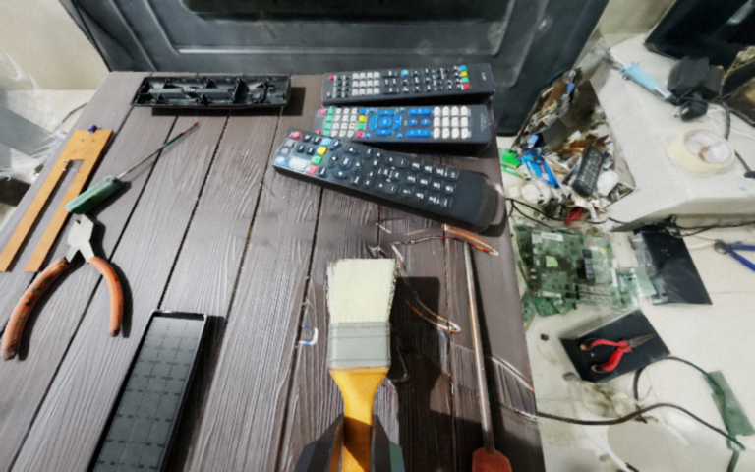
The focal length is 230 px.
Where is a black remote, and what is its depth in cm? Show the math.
Position in the image: (366, 164)
Edge pixels: (280, 144), (495, 209)
Apparent size = √((495 - 280)² + (209 - 144)²) = 225 px
True size ≈ 19.6 cm
Depth = focal length × true size / apparent size = 230 × 19.6 / 225 = 20.0 cm
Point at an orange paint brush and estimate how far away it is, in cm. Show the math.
Position in the image: (363, 363)
Edge pixels: (328, 362), (390, 366)
Apparent size = √((390 - 328)² + (366 - 362)²) = 62 px
True size ≈ 3.5 cm
Depth = focal length × true size / apparent size = 230 × 3.5 / 62 = 13.0 cm
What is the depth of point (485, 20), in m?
0.458
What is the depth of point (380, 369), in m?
0.130
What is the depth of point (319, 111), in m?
0.241
